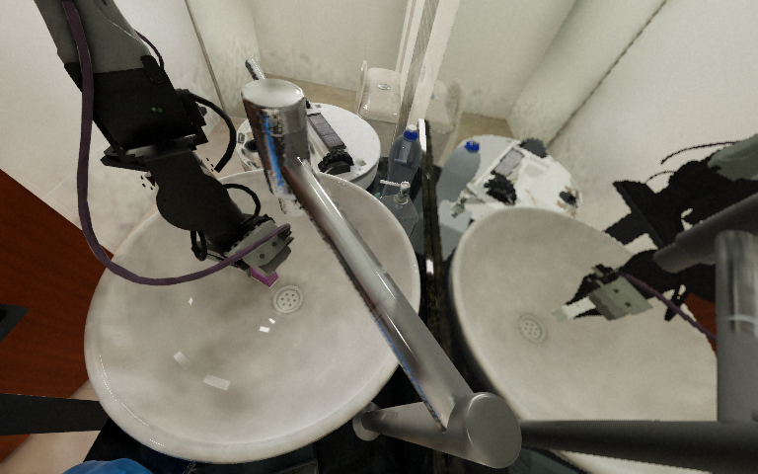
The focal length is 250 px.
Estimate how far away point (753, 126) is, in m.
0.087
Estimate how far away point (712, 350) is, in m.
0.090
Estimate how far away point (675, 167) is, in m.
0.108
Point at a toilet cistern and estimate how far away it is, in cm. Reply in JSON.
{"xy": [378, 89], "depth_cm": 107.7}
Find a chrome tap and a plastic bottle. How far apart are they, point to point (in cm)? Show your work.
Chrome tap: pixel (440, 424), depth ≈ 10.6 cm
Plastic bottle: pixel (405, 158), depth ≈ 47.1 cm
Difference in the image plane ≈ 22.4 cm
Depth difference = 47.1 − 10.6 = 36.5 cm
Straight-line distance = √(difference in the image plane² + depth difference²) = √(22.4² + 36.5²) = 42.8 cm
